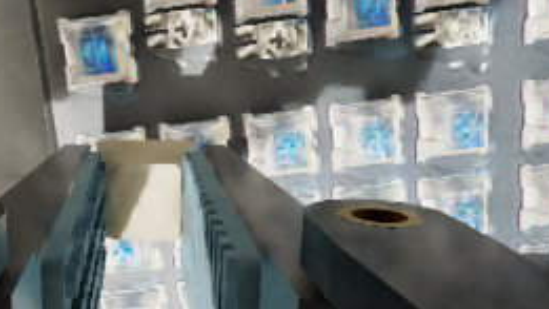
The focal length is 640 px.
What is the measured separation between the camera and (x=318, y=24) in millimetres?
148

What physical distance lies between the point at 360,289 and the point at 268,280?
1.7 cm

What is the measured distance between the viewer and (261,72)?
5.80 inches

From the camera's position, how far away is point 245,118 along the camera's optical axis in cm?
14.8

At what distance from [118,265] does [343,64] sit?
2.69 inches

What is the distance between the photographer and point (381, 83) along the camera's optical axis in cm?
15.3

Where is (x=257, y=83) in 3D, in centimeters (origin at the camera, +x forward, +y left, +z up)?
(14.8, 0.4, 1.6)

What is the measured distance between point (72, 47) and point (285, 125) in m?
0.05

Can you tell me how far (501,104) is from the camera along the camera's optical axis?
159 millimetres

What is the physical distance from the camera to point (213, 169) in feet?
0.31

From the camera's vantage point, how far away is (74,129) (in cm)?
14.2

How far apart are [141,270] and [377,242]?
0.382 ft

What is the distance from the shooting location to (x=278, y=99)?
149 millimetres

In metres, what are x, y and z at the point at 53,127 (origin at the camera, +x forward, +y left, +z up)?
(0.141, 0.051, 0.007)

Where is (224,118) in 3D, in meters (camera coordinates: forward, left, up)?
(0.147, 0.012, 0.008)

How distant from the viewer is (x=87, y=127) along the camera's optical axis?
14.2 centimetres
